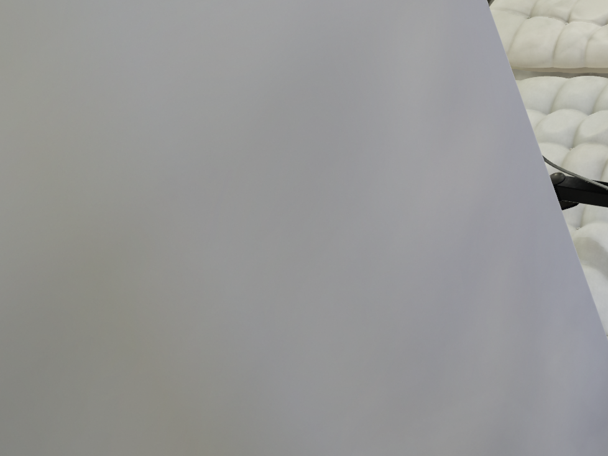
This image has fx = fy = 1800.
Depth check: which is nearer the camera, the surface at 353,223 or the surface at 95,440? The surface at 95,440
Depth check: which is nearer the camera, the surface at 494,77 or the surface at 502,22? The surface at 494,77
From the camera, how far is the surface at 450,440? About 1.77 meters
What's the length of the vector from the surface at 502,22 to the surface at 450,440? About 1.01 meters
